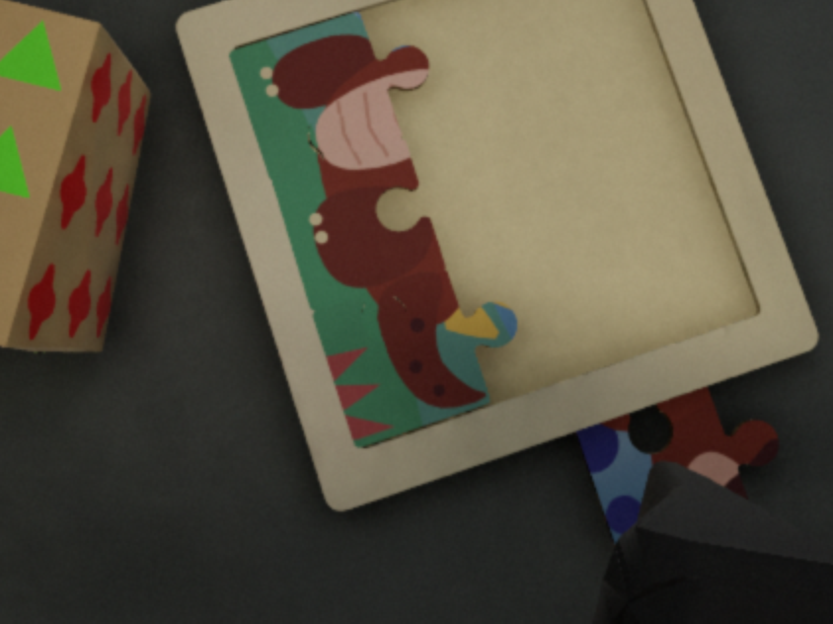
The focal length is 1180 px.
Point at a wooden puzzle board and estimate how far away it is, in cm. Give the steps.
Pixel: (634, 265)
Edge pixels: (250, 266), (732, 106)
Span in the image = sqrt((732 - 250)^2 + (266 - 106)^2) = 508 px
Real span: about 10.9 cm
Distance = focal length * real span / span in the image = 1180 * 10.9 / 508 = 25.3 cm
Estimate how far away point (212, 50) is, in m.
0.252
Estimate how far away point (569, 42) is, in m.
0.259
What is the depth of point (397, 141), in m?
0.251
